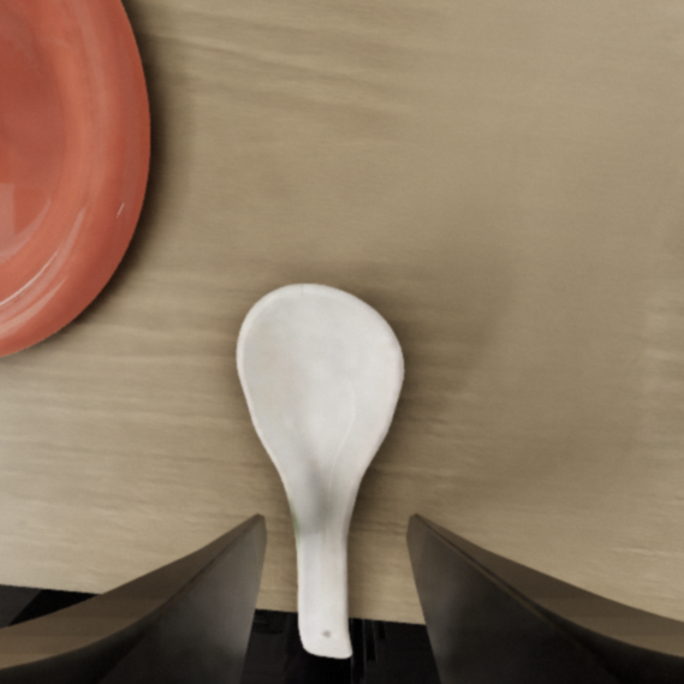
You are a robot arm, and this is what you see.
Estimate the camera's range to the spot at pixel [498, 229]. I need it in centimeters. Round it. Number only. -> 11
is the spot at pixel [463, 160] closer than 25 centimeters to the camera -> yes
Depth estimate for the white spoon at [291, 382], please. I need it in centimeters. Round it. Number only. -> 11
